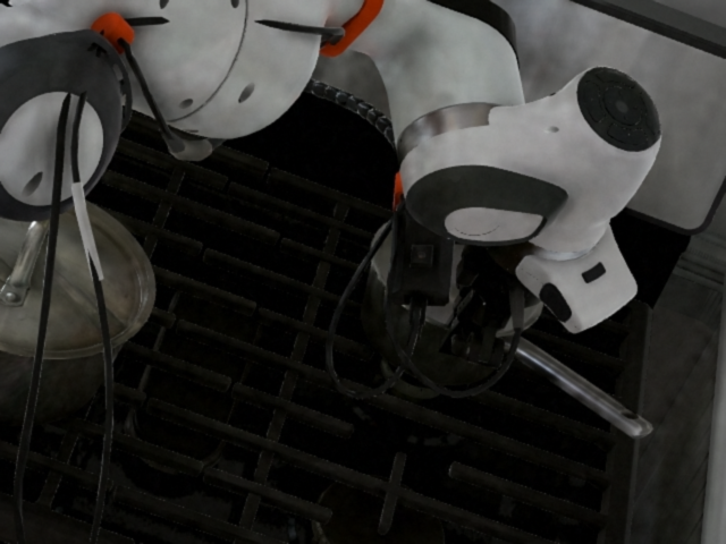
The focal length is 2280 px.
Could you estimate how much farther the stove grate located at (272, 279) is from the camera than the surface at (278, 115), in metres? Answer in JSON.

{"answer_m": 0.50}

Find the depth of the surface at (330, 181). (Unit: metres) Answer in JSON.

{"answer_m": 2.11}

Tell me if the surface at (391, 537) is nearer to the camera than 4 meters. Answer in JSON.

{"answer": true}

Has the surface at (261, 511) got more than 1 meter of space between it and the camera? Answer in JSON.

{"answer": true}

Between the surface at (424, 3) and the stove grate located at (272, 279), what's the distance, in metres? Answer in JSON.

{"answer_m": 0.42}

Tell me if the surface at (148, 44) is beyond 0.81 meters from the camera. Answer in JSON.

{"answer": true}

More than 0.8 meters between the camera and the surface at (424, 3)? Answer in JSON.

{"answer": true}

